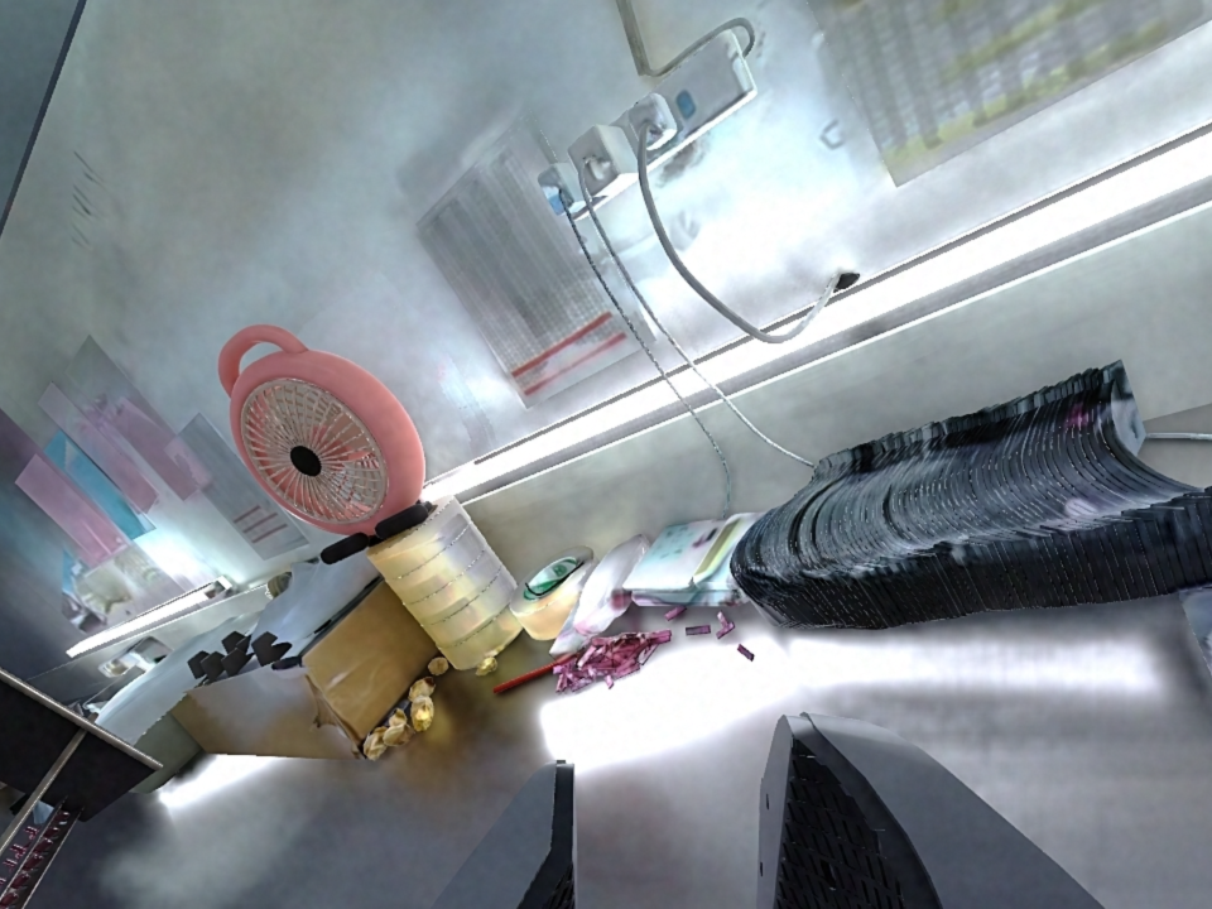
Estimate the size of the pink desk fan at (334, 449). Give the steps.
Physical span ≈ 28.4 cm
Endpoints: (238, 332), (402, 532)
Apparent span = √((402 - 238)² + (532 - 332)²) = 259 px
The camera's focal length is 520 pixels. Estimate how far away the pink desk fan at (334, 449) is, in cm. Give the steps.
Distance from the camera = focal length · physical span / apparent span = 520 · 28.4 / 259 = 57.0 cm
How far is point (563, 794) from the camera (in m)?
0.067
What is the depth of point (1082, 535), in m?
0.287
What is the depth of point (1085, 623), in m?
0.319
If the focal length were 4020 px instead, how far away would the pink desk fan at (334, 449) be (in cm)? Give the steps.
Distance from the camera = focal length · physical span / apparent span = 4020 · 28.4 / 259 = 440.8 cm
